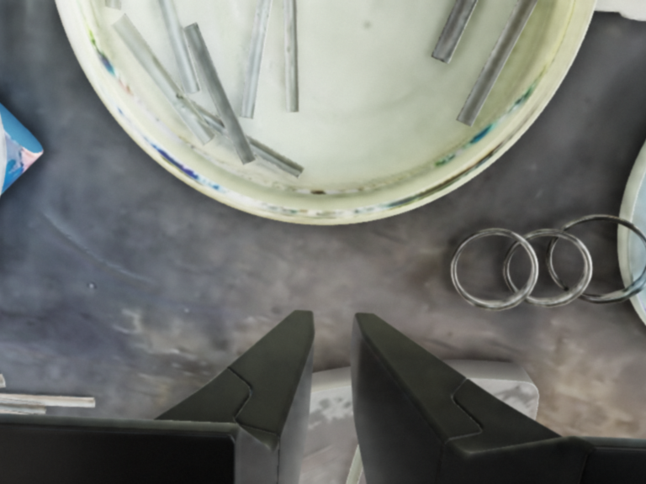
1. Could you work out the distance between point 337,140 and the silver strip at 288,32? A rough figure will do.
3 centimetres
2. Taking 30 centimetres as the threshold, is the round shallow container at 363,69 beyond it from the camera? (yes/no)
no
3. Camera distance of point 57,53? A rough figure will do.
12 centimetres
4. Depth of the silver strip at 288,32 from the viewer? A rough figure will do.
12 centimetres
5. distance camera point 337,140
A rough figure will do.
13 centimetres
